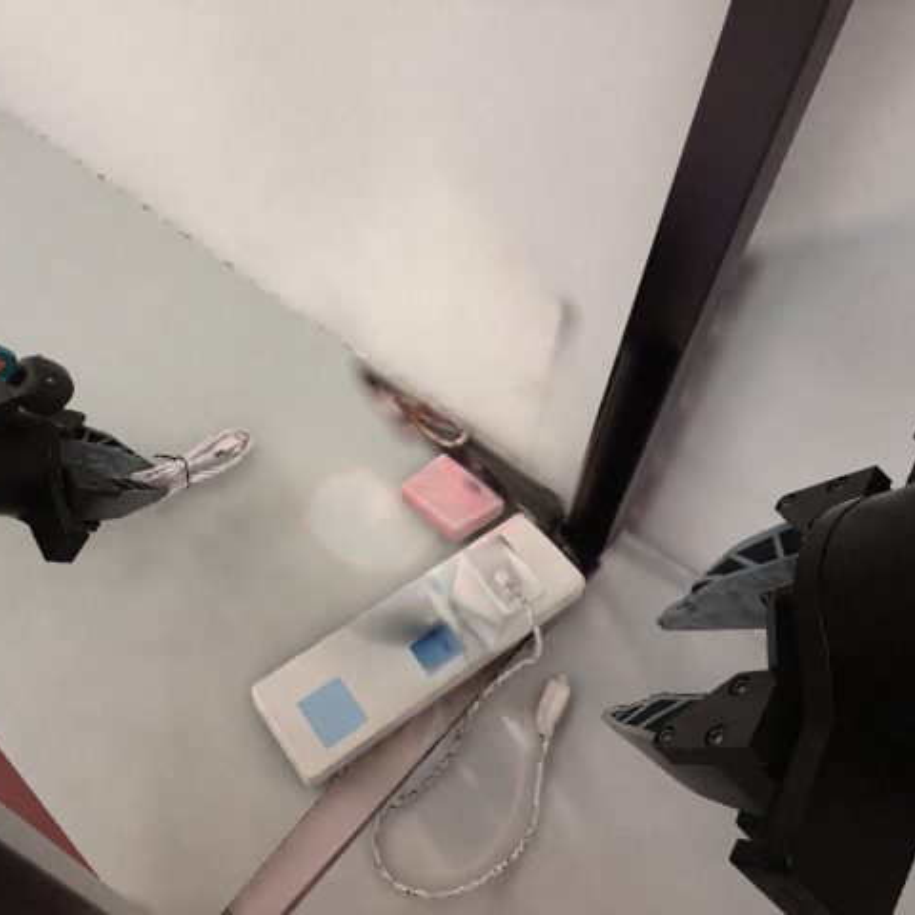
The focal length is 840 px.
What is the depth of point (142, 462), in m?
0.58
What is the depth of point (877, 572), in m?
0.17
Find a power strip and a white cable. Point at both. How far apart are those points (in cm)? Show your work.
Power strip: pixel (420, 624), depth ≈ 51.9 cm
White cable: pixel (549, 700), depth ≈ 50.8 cm
Difference in the image plane ≈ 8.9 cm
Depth difference = 51.9 − 50.8 = 1.1 cm
Total distance = √(difference in the image plane² + depth difference²) = √(8.9² + 1.1²) = 9.0 cm
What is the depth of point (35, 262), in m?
0.78
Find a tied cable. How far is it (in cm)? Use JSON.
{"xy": [170, 471], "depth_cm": 58.3}
